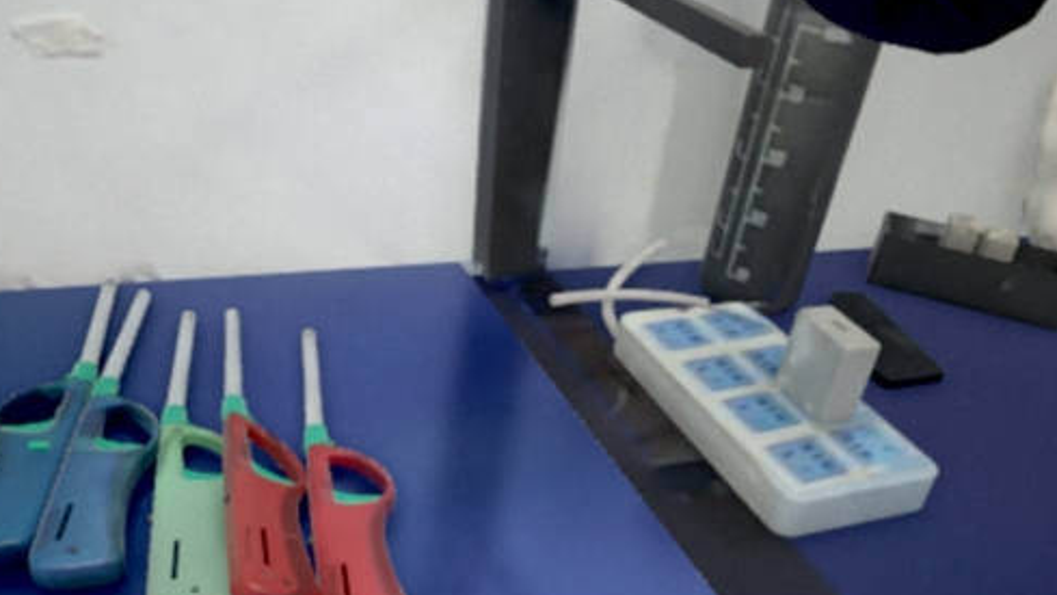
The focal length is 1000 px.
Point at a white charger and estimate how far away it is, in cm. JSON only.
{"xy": [841, 373], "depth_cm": 59.2}
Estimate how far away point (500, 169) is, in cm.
69.1
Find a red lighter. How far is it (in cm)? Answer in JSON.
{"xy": [264, 557], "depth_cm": 42.5}
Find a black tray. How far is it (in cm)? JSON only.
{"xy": [1027, 291], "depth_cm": 83.6}
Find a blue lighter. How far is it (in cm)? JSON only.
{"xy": [39, 455], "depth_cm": 48.3}
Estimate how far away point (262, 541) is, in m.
0.433
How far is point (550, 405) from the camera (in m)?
0.608
